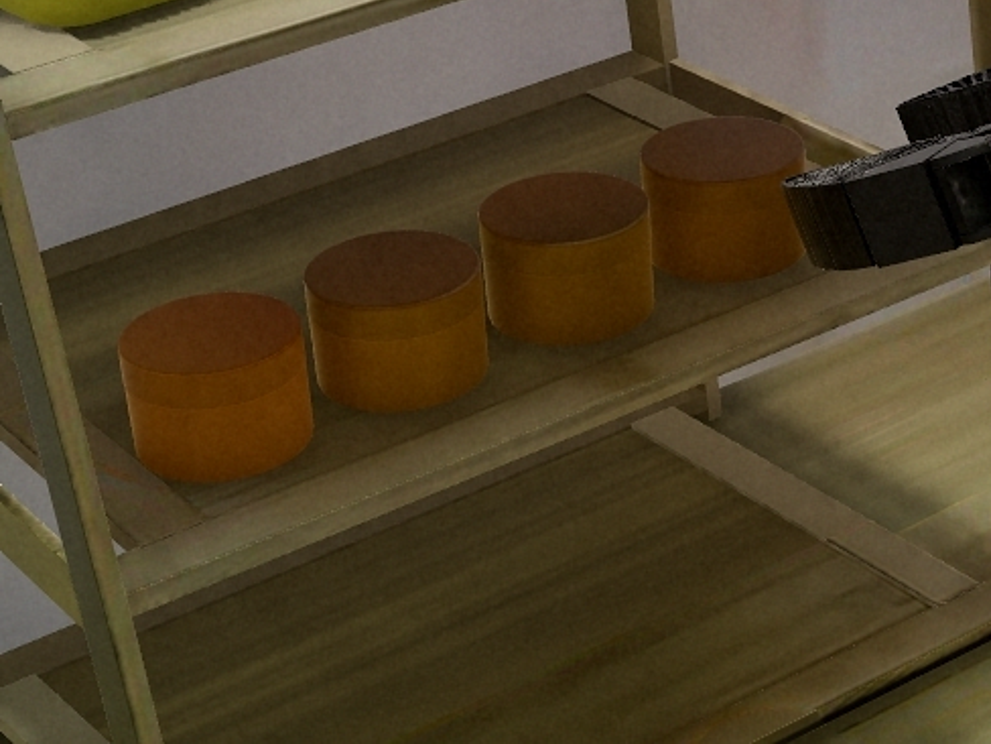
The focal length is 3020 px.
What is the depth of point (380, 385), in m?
0.876
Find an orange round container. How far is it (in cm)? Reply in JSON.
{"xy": [600, 303], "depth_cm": 90.5}
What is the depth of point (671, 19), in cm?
109.8
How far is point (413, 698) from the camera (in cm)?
98.4
